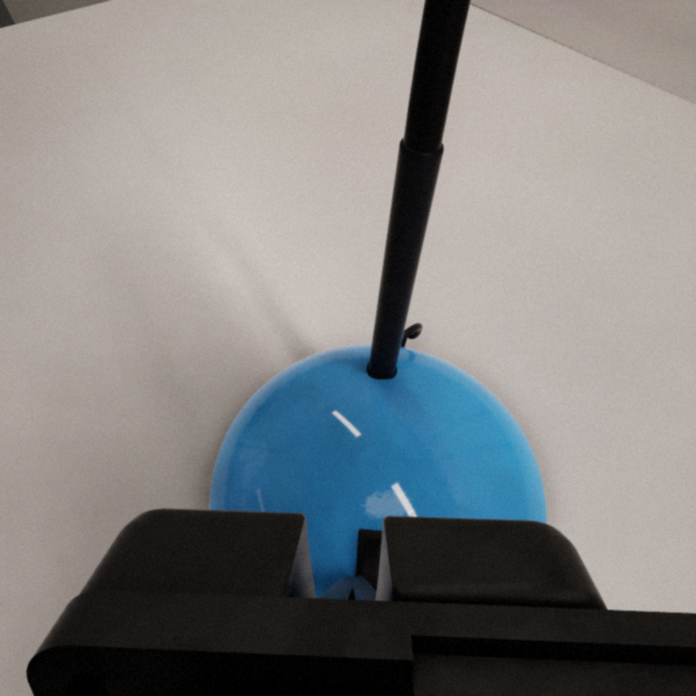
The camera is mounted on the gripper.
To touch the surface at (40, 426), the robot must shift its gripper 0.161 m left, 0.002 m up and 0.086 m forward.
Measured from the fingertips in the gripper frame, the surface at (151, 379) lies 0.111 m left, 0.018 m up and 0.109 m forward.
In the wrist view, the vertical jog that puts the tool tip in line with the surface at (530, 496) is 0.003 m up.
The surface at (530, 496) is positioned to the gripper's right.
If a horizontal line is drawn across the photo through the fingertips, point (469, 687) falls below it.
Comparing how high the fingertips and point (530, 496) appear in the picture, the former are lower.
